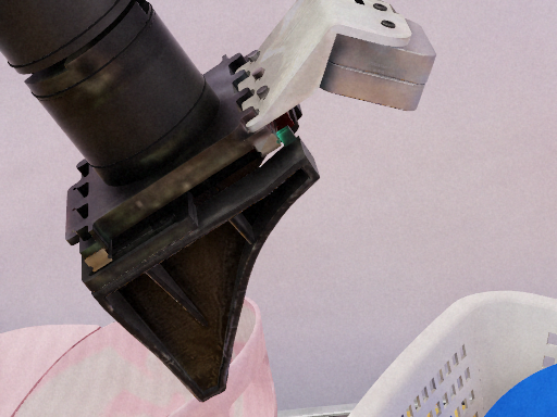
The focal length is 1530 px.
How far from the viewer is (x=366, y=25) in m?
0.57

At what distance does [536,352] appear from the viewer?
86.6 cm

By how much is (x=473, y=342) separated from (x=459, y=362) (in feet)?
0.07

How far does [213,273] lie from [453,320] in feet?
0.84

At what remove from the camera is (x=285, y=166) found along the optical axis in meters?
0.58

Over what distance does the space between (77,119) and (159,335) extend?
0.10m

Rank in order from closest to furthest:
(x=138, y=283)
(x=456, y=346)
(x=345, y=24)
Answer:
(x=345, y=24), (x=138, y=283), (x=456, y=346)

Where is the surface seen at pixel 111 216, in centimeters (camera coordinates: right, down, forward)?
(-6.4, 0.3, 58.6)

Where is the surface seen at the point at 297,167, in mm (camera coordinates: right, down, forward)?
(7, -15, 577)

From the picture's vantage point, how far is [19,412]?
0.86m

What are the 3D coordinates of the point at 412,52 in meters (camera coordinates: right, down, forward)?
(0.050, -0.059, 0.575)

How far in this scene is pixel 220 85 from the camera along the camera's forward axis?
0.62 m

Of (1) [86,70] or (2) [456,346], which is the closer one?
(1) [86,70]

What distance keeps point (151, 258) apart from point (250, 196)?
0.151 feet

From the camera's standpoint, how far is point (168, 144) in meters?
0.59

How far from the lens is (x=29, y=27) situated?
1.838 feet

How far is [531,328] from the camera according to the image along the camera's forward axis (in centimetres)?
86.6

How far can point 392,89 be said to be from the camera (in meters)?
0.58

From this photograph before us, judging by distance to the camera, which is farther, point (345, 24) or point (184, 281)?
point (184, 281)

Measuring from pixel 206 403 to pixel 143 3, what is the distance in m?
0.21

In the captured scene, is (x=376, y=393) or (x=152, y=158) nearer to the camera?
(x=152, y=158)

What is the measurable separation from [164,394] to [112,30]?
0.35 metres

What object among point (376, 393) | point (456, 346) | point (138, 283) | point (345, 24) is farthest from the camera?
point (456, 346)
